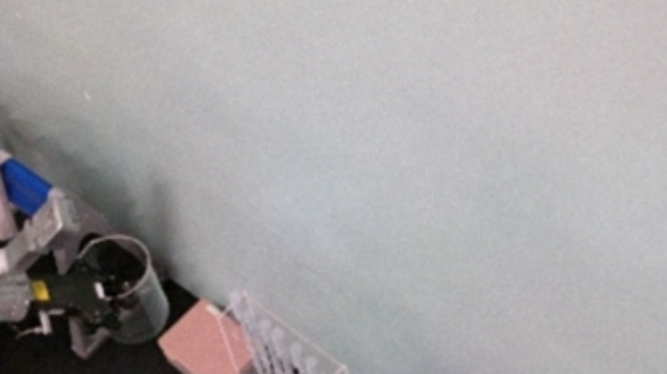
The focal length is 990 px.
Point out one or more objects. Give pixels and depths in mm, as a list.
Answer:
- pink pipette tip box (204, 343): 1239 mm

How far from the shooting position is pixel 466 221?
74.0cm

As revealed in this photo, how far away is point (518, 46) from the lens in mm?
570

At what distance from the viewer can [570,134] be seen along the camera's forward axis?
593mm

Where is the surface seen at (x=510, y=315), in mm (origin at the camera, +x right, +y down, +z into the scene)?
(141, 102, 795)

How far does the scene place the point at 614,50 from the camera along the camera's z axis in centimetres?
52.4

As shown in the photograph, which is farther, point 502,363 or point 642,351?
point 502,363

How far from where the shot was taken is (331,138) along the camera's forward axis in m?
0.789

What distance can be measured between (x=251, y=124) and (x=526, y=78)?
1.110 feet

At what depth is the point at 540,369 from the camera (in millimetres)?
824

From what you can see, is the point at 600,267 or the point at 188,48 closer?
the point at 600,267

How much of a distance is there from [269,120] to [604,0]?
38.6cm

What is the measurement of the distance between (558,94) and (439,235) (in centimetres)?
23.1

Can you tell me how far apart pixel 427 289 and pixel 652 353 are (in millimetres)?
218

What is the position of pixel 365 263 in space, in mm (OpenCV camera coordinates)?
(29, 70, 911)

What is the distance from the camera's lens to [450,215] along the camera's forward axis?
0.749 m

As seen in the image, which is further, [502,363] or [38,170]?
[38,170]

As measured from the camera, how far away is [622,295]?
672 millimetres
